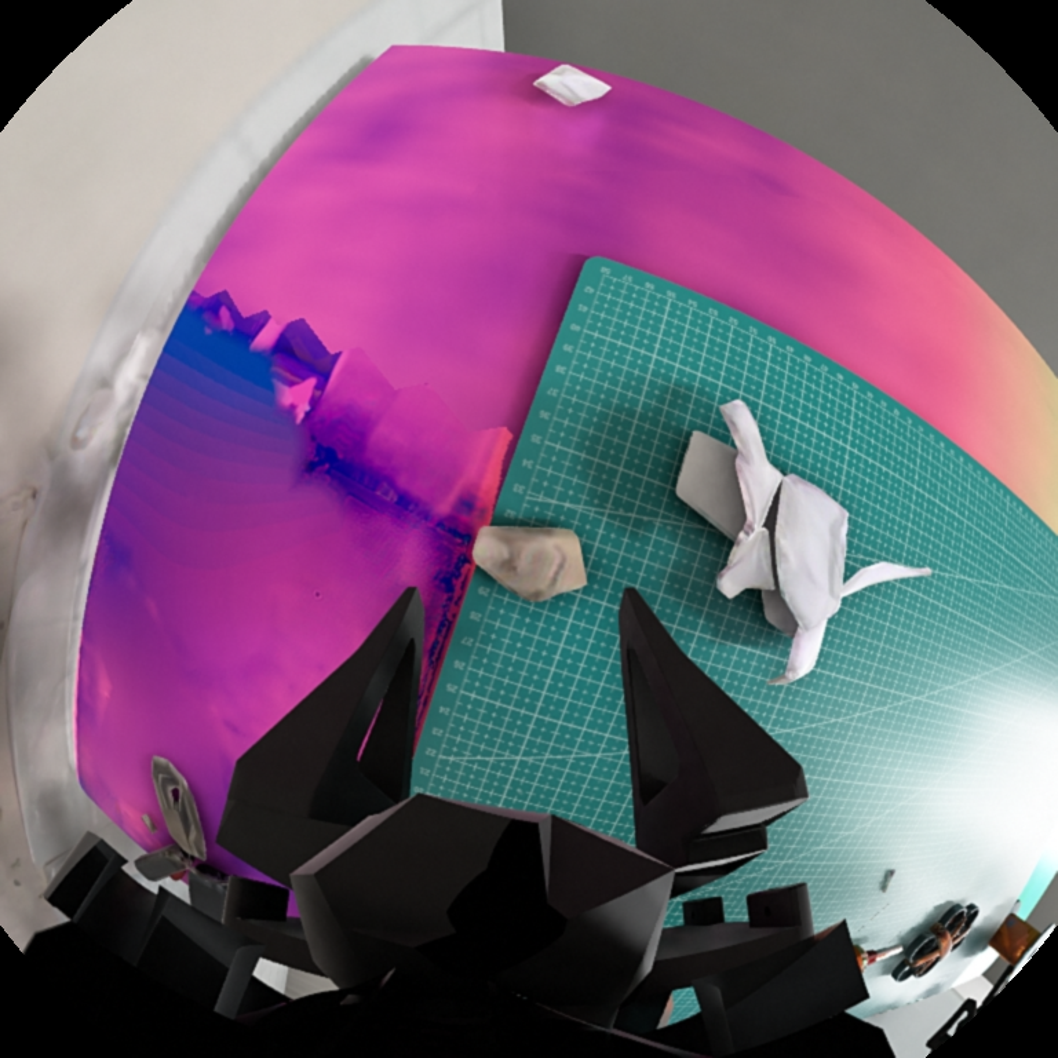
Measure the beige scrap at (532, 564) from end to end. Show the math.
Physical size ≈ 3.8 cm
Opposite edges: (476, 564), (583, 564)
Size in pixels = 583 - 476 = 107 px
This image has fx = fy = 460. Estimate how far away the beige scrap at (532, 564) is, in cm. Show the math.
Depth = focal length · physical size / size in pixels = 460 · 3.8 / 107 = 16.3 cm
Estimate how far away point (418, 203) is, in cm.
18.0
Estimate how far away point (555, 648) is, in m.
0.166
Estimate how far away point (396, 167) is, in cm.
18.1
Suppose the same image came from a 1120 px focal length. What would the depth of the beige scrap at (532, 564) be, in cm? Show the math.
Depth = focal length · physical size / size in pixels = 1120 · 3.8 / 107 = 39.8 cm
